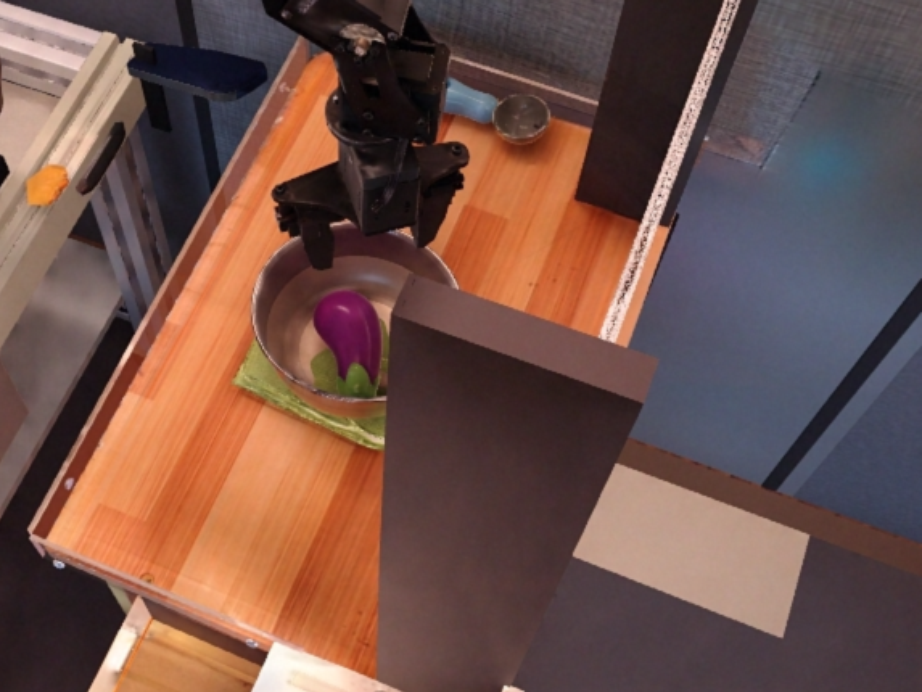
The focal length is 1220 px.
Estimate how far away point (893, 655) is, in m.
1.143
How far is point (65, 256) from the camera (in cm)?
116.7
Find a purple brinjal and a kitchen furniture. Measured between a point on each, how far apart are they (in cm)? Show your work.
Purple brinjal: at (345, 332), depth ≈ 70.1 cm
Kitchen furniture: at (137, 620), depth ≈ 73.5 cm
Gap in the image plane ≈ 21.4 cm
Depth gap = 73.5 - 70.1 = 3.4 cm
Distance = √(gap in the image plane² + depth gap²) = √(21.4² + 3.4²) = 21.7 cm
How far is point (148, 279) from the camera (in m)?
1.090
